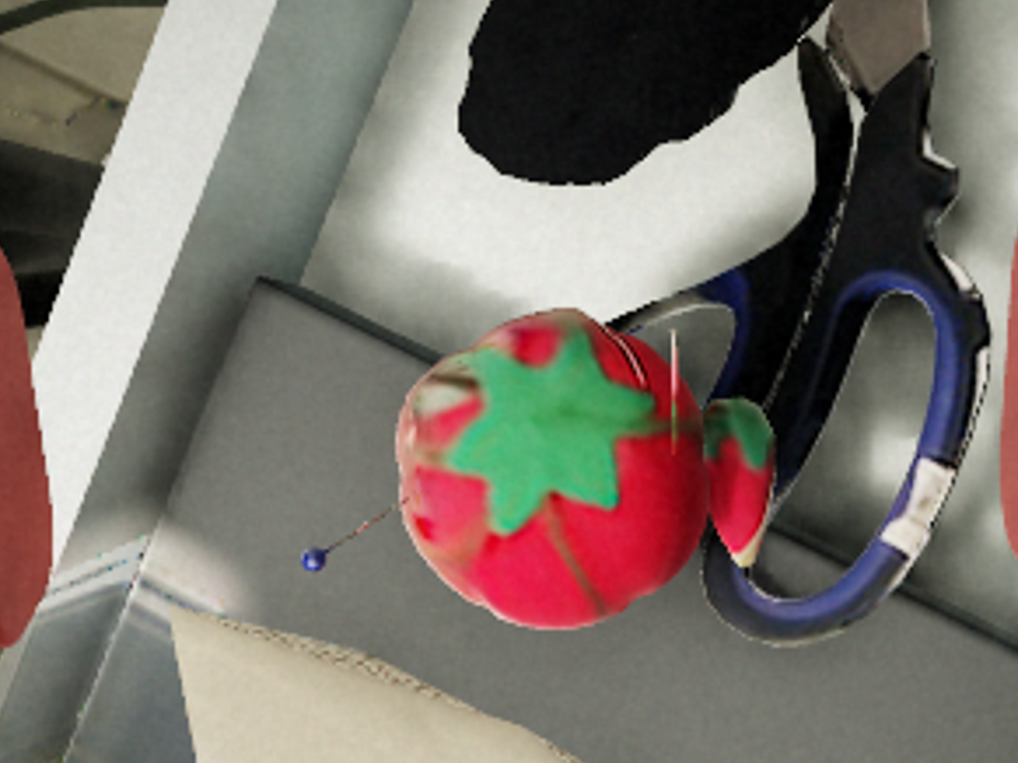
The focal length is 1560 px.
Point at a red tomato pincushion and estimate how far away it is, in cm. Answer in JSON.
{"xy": [557, 484], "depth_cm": 22.2}
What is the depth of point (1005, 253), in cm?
27.0
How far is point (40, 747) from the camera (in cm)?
30.0
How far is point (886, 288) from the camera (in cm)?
25.5
